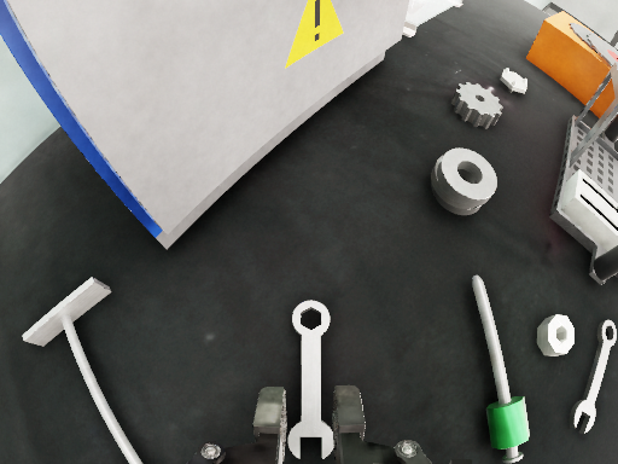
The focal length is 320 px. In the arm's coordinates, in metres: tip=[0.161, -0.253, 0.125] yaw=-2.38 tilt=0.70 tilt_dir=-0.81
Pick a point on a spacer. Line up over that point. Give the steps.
Spacer: at (553, 341)
Where the gripper would land: (309, 400)
Error right in the picture ≈ 0.132 m
Error up in the picture ≈ 0.015 m
Picture right, in the arm's axes = (cos(yaw), sin(yaw)) = (cos(-2.38), sin(-2.38)) = (-0.724, -0.690)
Picture up, in the arm's axes = (-sin(yaw), cos(yaw)) = (0.690, -0.724)
Move = error right × picture right + error up × picture up = 0.132 × (-0.724, -0.690) + 0.015 × (0.690, -0.724) = (-0.085, -0.102) m
New position = tip + move = (0.161, -0.253) + (-0.085, -0.102) = (0.076, -0.355) m
Distance to move = √((-0.085)² + (-0.102)²) = 0.133 m
Lined up before the move (within 0.02 m)? 0.133 ≥ 0.02, so no
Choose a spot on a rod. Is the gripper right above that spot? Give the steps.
Rod: at (503, 425)
Where the gripper would land: (309, 400)
Error right in the picture ≈ 0.090 m
Error up in the picture ≈ -0.022 m
Picture right, in the arm's axes = (cos(yaw), sin(yaw)) = (cos(-2.38), sin(-2.38)) = (-0.724, -0.690)
Picture up, in the arm's axes = (-sin(yaw), cos(yaw)) = (0.690, -0.724)
Move = error right × picture right + error up × picture up = 0.090 × (-0.724, -0.690) + (-0.022) × (0.690, -0.724) = (-0.080, -0.046) m
New position = tip + move = (0.161, -0.253) + (-0.080, -0.046) = (0.081, -0.299) m
Distance to move = √((-0.080)² + (-0.046)²) = 0.092 m
Lined up (within 0.02 m)? 0.092 ≥ 0.02, so no
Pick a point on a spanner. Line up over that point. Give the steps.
Spanner: at (588, 406)
Where the gripper would land: (309, 400)
Error right in the picture ≈ 0.164 m
Error up in the picture ≈ -0.031 m
Picture right, in the arm's axes = (cos(yaw), sin(yaw)) = (cos(-2.38), sin(-2.38)) = (-0.724, -0.690)
Picture up, in the arm's axes = (-sin(yaw), cos(yaw)) = (0.690, -0.724)
Move = error right × picture right + error up × picture up = 0.164 × (-0.724, -0.690) + (-0.031) × (0.690, -0.724) = (-0.140, -0.091) m
New position = tip + move = (0.161, -0.253) + (-0.140, -0.091) = (0.021, -0.344) m
Distance to move = √((-0.140)² + (-0.091)²) = 0.167 m
Lined up before the move (within 0.02 m)? 0.167 ≥ 0.02, so no
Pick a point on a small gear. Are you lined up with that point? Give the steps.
Small gear: at (482, 114)
Where the gripper would land: (309, 400)
Error right in the picture ≈ 0.127 m
Error up in the picture ≈ 0.176 m
Picture right, in the arm's axes = (cos(yaw), sin(yaw)) = (cos(-2.38), sin(-2.38)) = (-0.724, -0.690)
Picture up, in the arm's axes = (-sin(yaw), cos(yaw)) = (0.690, -0.724)
Move = error right × picture right + error up × picture up = 0.127 × (-0.724, -0.690) + 0.176 × (0.690, -0.724) = (0.029, -0.215) m
New position = tip + move = (0.161, -0.253) + (0.029, -0.215) = (0.190, -0.468) m
Distance to move = √(0.029² + (-0.215)²) = 0.217 m
Lined up (within 0.02 m)? 0.217 ≥ 0.02, so no
